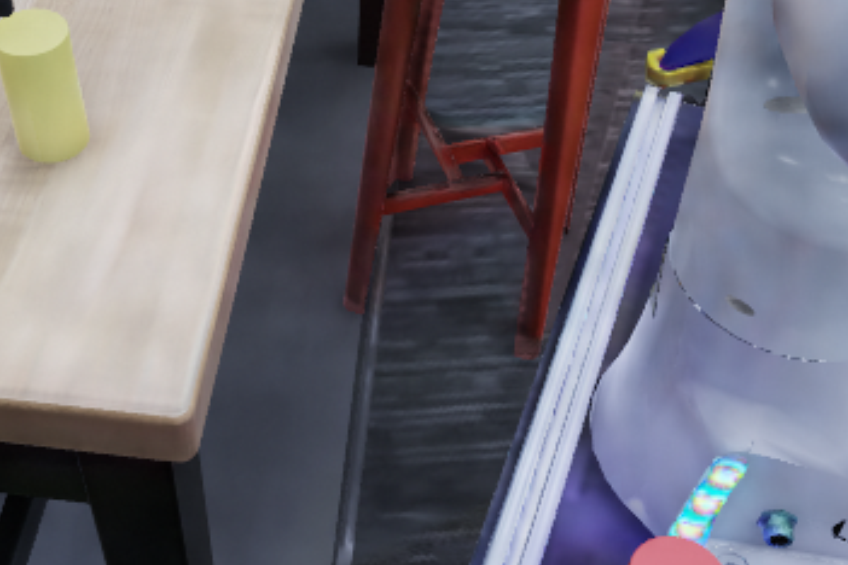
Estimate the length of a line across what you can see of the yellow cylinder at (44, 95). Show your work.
Actual span ≈ 8.4 cm
Endpoints: (23, 10), (61, 161)
Apparent span = √((61 − 23)² + (161 − 10)²) = 156 px
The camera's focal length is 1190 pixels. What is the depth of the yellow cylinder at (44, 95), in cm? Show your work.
Depth = focal length × actual span ÷ apparent span = 1190 × 8.4 ÷ 156 = 64.1 cm
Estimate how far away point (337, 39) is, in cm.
230.8
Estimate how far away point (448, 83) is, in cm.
221.8
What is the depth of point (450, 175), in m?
1.749
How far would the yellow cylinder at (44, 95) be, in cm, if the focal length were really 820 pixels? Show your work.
Depth = focal length × actual span ÷ apparent span = 820 × 8.4 ÷ 156 = 44.2 cm
